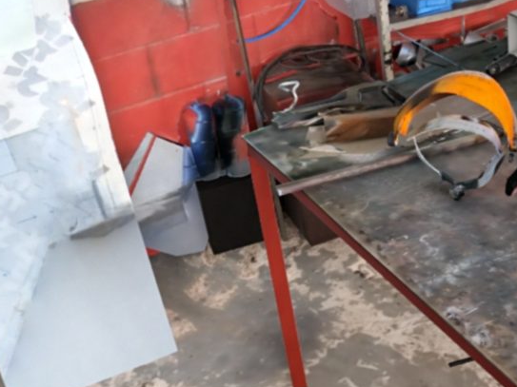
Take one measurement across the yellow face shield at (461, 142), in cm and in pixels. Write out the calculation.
Physical size ~ 25.3 cm
Edges: (425, 84), (486, 182)
Apparent size = sqrt((486 - 425)**2 + (182 - 84)**2) = 115 px
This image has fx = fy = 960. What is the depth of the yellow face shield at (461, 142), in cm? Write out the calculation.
Depth = focal length * physical size / apparent size = 960 * 25.3 / 115 = 211.2 cm
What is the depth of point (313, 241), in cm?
349.6
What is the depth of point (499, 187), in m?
2.087
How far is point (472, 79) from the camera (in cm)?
204.5
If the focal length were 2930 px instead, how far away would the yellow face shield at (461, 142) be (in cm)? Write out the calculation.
Depth = focal length * physical size / apparent size = 2930 * 25.3 / 115 = 644.6 cm
